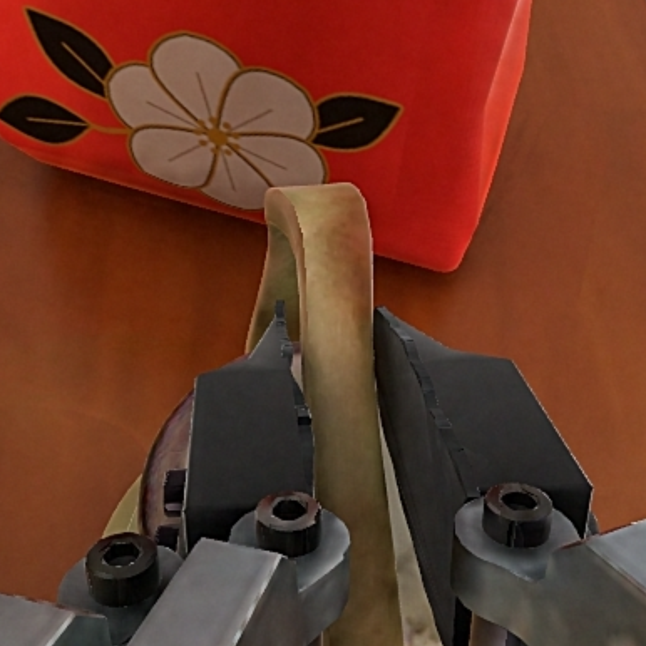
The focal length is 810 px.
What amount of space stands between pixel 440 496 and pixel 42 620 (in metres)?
0.043

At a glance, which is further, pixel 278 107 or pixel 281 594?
pixel 278 107

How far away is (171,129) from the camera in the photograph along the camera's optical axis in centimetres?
36.1

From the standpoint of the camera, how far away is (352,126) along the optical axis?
335mm

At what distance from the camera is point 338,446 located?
10.6 cm

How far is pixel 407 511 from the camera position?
0.325ft

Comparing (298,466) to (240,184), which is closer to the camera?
(298,466)

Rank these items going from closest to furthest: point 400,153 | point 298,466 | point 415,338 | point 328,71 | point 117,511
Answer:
point 298,466 → point 415,338 → point 117,511 → point 328,71 → point 400,153

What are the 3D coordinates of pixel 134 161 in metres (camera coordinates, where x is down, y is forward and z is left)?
(-0.076, 0.383, 0.089)

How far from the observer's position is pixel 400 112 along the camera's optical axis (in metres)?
0.325

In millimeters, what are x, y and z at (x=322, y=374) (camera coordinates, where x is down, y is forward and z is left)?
(7, 111, 0)

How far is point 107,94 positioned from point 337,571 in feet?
1.076

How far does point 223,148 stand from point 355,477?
0.280 metres

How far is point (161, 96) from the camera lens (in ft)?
1.137

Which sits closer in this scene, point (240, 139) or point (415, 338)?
point (415, 338)

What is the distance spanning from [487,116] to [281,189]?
0.733 ft

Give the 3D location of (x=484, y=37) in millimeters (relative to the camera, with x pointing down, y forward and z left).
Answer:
(-101, 291, -57)

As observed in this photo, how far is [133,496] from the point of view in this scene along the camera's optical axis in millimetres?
211

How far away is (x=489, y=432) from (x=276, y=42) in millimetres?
259

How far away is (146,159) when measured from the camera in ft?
1.247

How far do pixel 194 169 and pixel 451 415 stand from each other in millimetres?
313

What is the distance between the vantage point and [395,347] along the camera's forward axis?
10.5 cm

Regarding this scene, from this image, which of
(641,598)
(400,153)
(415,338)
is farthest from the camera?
(400,153)
